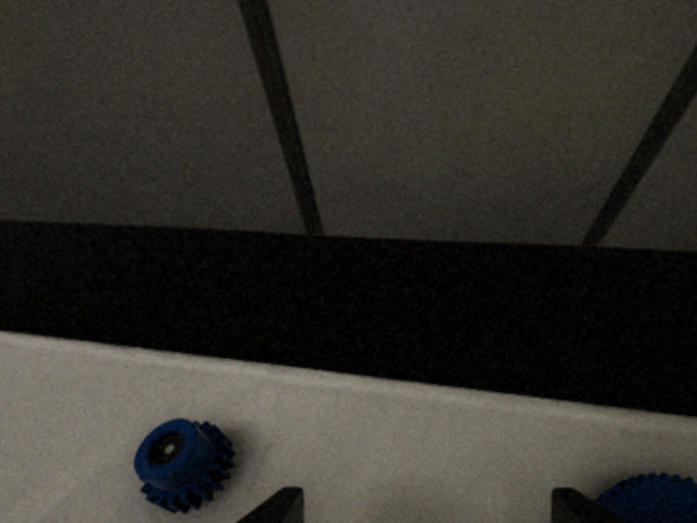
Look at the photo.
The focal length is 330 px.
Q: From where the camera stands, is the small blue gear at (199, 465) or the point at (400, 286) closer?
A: small blue gear at (199, 465)
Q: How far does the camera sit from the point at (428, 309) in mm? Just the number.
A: 153
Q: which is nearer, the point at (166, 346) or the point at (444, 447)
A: point at (444, 447)
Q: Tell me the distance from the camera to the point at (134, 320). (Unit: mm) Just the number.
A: 173
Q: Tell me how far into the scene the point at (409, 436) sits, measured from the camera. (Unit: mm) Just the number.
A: 107
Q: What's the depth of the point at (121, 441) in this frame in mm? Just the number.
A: 123
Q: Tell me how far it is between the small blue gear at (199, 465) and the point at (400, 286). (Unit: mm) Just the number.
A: 105
